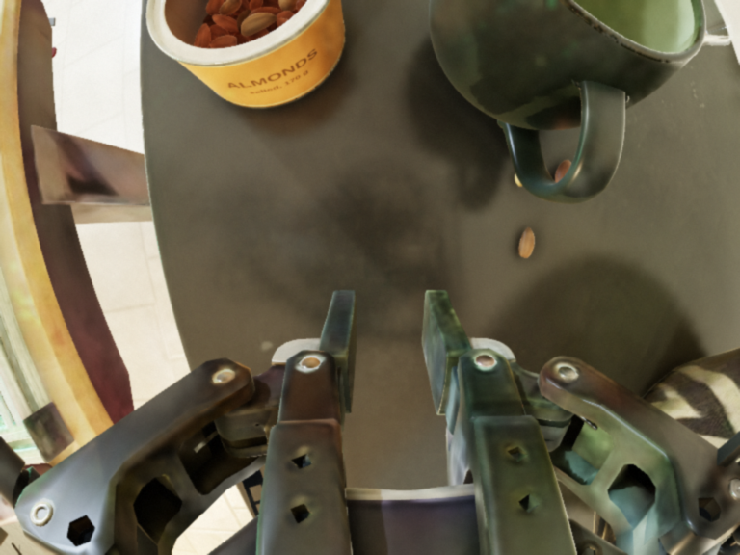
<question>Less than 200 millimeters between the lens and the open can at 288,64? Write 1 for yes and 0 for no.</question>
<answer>1</answer>
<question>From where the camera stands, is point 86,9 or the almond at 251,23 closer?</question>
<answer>It looks like the almond at 251,23 is nearer.</answer>
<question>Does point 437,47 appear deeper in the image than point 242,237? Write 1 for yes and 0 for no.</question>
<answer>0</answer>
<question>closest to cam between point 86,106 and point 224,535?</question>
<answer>That would be point 86,106.</answer>
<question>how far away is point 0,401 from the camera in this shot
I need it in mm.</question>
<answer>Point 0,401 sits about 169 millimeters away.</answer>
